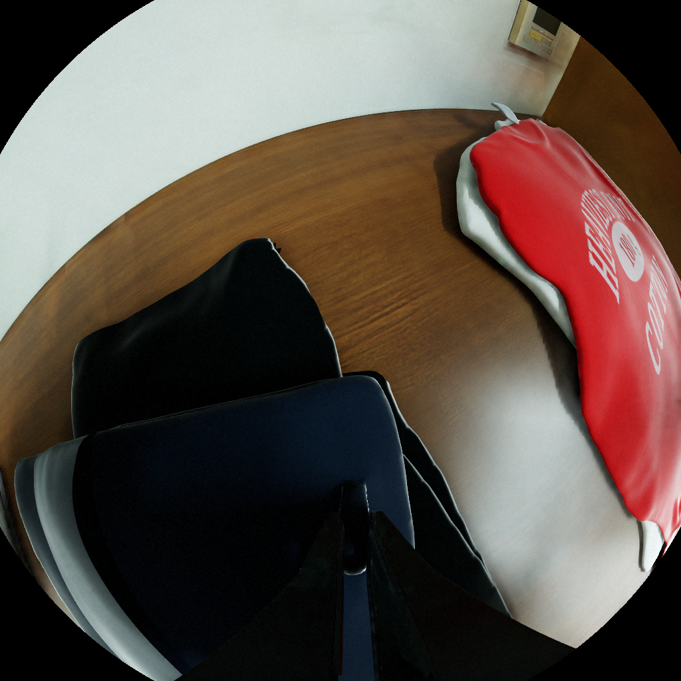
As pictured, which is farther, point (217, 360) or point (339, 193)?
point (339, 193)

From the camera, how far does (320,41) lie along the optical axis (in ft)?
0.444

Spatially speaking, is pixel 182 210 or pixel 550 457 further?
pixel 182 210

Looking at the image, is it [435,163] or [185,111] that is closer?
[185,111]

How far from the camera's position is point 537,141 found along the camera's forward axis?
0.635ft

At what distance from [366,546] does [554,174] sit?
33.9 centimetres

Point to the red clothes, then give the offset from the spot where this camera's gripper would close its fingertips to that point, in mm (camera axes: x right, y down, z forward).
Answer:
[529,193], offset (153, -182, 89)

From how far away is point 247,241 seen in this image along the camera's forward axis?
0.157m

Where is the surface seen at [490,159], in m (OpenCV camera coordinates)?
(0.131, -0.158, 0.171)

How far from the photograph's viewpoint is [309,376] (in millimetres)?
141

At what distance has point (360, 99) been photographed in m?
0.219

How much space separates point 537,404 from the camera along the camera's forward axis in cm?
14.6

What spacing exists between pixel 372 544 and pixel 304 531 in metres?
0.026

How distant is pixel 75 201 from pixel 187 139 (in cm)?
13.2

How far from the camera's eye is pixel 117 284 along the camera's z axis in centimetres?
17.2

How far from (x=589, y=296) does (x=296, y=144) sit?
0.983 ft

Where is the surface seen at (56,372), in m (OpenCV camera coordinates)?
(-0.268, 0.030, 0.148)

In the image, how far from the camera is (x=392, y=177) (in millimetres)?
203
